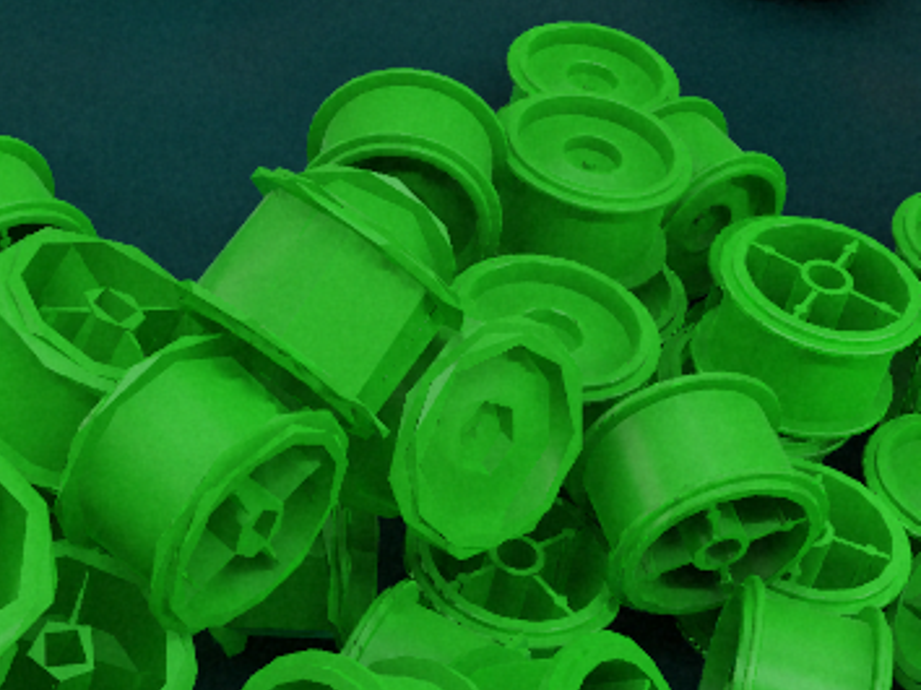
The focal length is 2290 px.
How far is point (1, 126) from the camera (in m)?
0.445
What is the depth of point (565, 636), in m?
0.337
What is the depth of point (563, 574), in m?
0.359
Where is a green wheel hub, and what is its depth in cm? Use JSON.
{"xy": [695, 519], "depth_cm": 33.5}
